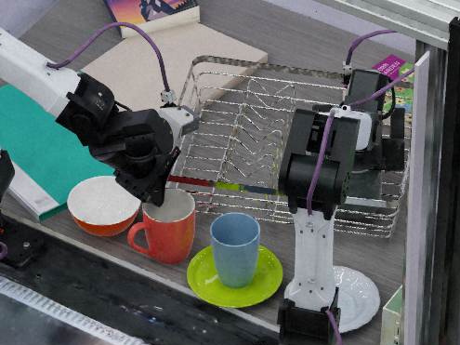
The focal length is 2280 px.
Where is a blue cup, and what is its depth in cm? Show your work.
Location: (232, 260)
Edges: (235, 212), (235, 289)
Span in pixels = 289 - 212 = 77 px
True span ~ 12.3 cm
Distance from the camera = focal length * true span / span in pixels = 2280 * 12.3 / 77 = 364.2 cm
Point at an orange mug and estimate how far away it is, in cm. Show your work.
Location: (164, 234)
Edges: (151, 257), (184, 190)
Span in pixels = sqrt((184 - 151)**2 + (257 - 190)**2) = 75 px
True span ~ 11.9 cm
Distance from the camera = focal length * true span / span in pixels = 2280 * 11.9 / 75 = 361.8 cm
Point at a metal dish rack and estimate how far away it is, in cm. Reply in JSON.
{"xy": [223, 59], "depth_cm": 384.2}
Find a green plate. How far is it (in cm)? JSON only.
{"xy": [203, 263], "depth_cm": 363.8}
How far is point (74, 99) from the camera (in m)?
3.393
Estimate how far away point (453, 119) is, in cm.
257.5
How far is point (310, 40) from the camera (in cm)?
406.6
